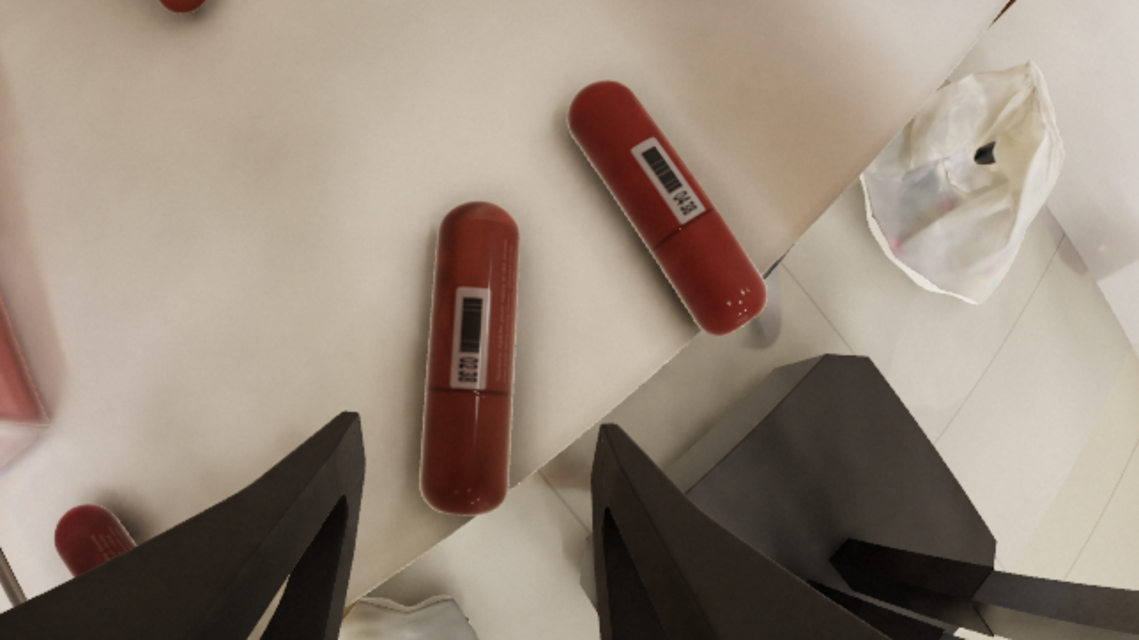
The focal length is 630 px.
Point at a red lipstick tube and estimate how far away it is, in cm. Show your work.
Position in the image: (490, 244)
Edges: (462, 516), (478, 201)
Apparent size = sqrt((478 - 462)^2 + (516 - 201)^2) = 315 px
Real size: about 7.6 cm
Distance from the camera = focal length * real size / apparent size = 630 * 7.6 / 315 = 15.2 cm
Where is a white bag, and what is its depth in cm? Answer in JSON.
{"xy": [927, 179], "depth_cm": 110.3}
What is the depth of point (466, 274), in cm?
15.2
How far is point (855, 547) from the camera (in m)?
0.789
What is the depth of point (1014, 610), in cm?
41.4
